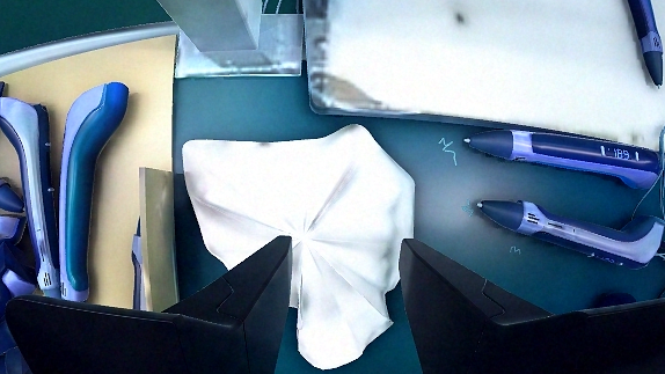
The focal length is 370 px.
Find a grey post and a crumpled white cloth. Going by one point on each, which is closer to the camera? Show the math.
Grey post: at (220, 21), depth ~ 18.3 cm
Crumpled white cloth: at (353, 192), depth ~ 20.7 cm
Comparison: 18.3 < 20.7
Answer: grey post
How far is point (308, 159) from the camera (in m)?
0.215
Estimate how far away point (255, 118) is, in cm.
23.7
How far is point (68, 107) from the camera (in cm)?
23.2
